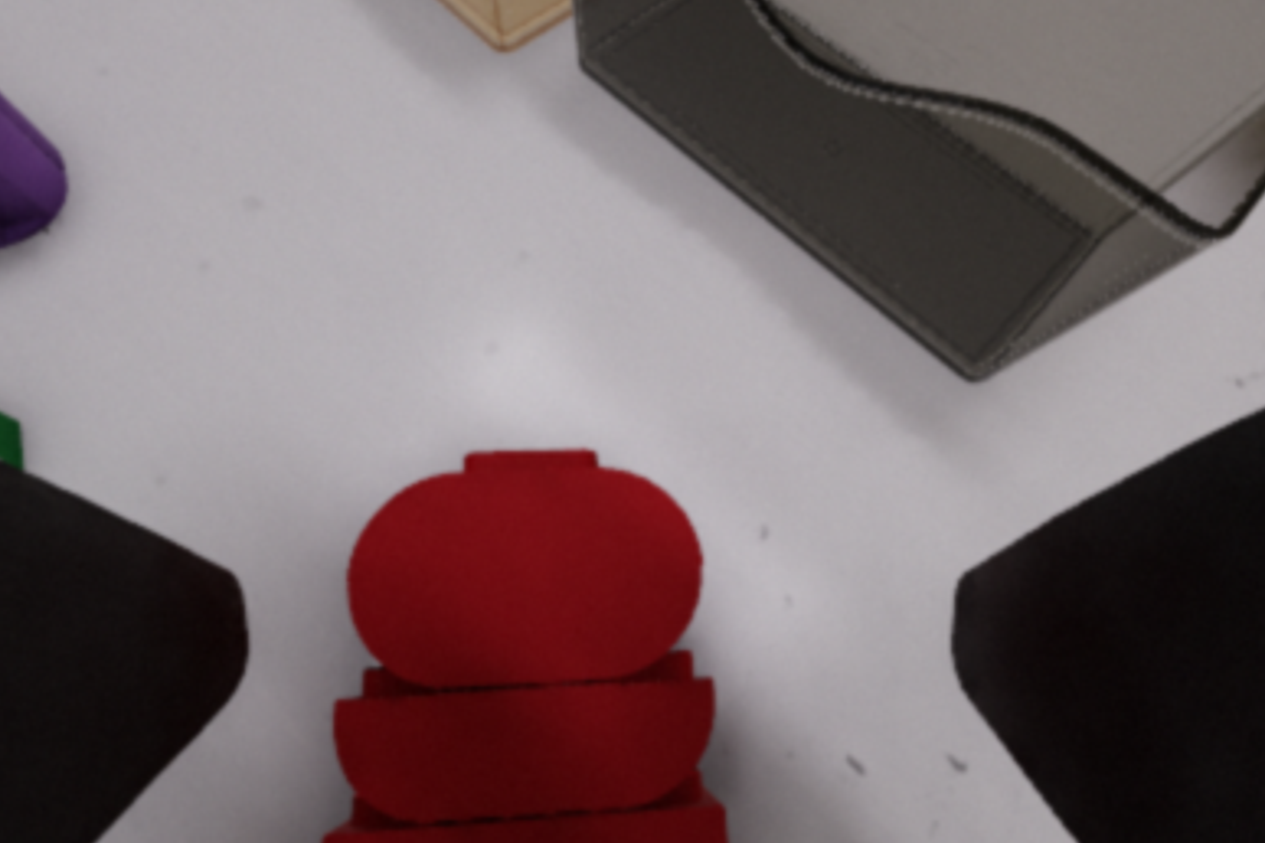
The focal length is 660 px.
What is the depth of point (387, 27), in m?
0.204
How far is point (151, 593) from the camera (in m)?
0.063
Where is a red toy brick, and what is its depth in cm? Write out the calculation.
Pixel: (511, 753)
Edge pixels: (336, 748), (712, 728)
Span in the image = sqrt((712 - 336)^2 + (748 - 728)^2) = 377 px
Actual span: about 6.2 cm
Distance from the camera = focal length * actual span / span in the image = 660 * 6.2 / 377 = 10.9 cm
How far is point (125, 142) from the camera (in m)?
0.183
